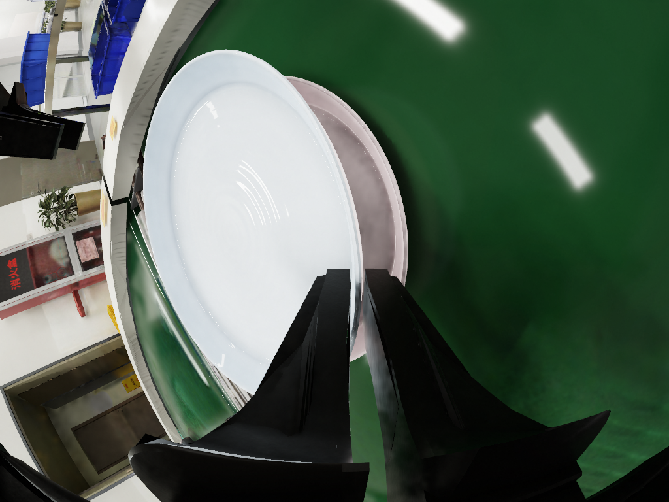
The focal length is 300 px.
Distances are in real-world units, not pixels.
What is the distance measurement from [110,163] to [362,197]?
1.226ft

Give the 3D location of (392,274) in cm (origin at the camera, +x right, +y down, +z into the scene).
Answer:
(2.8, 1.2, 14.4)

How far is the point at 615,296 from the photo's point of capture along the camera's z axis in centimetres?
8.9

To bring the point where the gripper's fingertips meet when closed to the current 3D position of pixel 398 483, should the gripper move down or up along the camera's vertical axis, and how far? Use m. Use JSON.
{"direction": "down", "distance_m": 0.028}

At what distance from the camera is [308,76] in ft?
0.494

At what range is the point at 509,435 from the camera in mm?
33

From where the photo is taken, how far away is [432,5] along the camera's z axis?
3.94 inches

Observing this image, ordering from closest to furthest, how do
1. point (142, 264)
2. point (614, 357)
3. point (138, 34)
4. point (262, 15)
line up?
point (614, 357) < point (262, 15) < point (138, 34) < point (142, 264)

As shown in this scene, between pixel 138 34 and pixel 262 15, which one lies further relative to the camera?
pixel 138 34

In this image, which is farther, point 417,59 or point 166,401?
point 166,401

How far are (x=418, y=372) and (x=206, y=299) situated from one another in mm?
177

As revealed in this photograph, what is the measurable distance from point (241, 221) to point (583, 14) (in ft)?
0.602

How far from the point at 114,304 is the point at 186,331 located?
35.1 centimetres

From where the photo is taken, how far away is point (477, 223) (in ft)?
0.399

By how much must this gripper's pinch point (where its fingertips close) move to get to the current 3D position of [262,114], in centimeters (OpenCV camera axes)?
(-3.8, -7.1, 1.3)

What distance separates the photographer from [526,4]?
7.7 centimetres

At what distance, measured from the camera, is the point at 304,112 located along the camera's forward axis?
0.305 ft

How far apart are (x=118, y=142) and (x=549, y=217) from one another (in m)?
0.404

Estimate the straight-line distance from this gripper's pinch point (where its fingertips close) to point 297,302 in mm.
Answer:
40

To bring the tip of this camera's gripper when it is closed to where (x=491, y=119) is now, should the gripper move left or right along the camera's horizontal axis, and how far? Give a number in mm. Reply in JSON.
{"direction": "right", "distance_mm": 58}

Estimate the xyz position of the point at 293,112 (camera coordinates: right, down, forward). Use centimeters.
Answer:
(-1.6, -5.3, 10.7)

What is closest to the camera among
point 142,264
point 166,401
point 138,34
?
point 138,34

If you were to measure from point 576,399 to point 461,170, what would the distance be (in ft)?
0.428

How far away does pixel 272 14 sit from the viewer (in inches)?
5.94

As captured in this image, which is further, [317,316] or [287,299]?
[287,299]

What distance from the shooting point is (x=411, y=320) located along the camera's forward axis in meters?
0.068

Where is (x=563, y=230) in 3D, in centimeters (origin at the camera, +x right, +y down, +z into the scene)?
(9.4, -0.8, 9.9)
